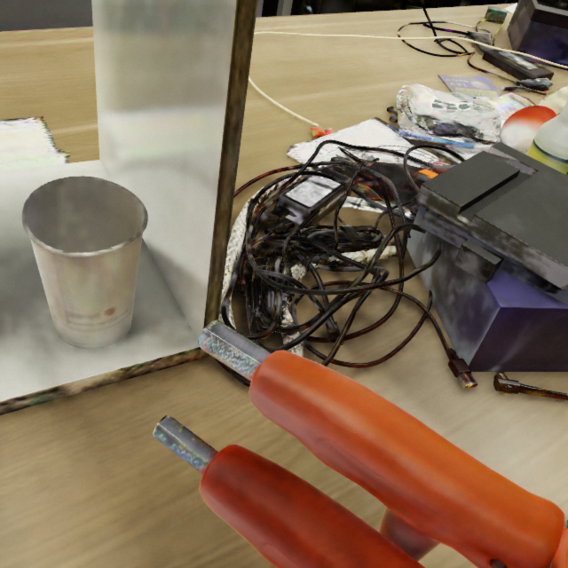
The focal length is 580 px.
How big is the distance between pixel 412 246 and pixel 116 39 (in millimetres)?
356

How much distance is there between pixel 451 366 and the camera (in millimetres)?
512

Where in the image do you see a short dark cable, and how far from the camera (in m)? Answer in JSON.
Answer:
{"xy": [507, 389], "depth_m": 0.501}

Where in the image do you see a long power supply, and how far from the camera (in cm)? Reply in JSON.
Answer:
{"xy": [514, 64], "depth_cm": 114.7}

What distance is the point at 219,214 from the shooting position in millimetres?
386

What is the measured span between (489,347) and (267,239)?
23.1 cm

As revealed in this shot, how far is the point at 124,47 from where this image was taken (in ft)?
1.572

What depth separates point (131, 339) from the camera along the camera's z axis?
18.24 inches

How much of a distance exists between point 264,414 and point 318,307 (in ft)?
1.092

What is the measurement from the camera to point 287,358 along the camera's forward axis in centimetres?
17.4

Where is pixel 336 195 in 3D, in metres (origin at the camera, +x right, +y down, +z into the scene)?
(0.060, -0.100, 0.656)

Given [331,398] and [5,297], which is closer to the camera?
[331,398]

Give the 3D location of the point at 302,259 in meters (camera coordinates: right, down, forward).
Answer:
(0.018, -0.025, 0.583)

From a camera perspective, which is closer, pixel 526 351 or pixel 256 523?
pixel 256 523

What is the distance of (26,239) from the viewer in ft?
1.741

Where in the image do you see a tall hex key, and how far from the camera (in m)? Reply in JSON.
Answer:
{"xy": [284, 538], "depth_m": 0.158}

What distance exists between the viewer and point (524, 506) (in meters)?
0.148

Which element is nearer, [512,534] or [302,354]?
[512,534]

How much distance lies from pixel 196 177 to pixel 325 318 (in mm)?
159

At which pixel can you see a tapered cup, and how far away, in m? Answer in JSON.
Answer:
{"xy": [90, 265], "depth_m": 0.381}

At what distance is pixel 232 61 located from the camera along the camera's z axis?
1.043ft
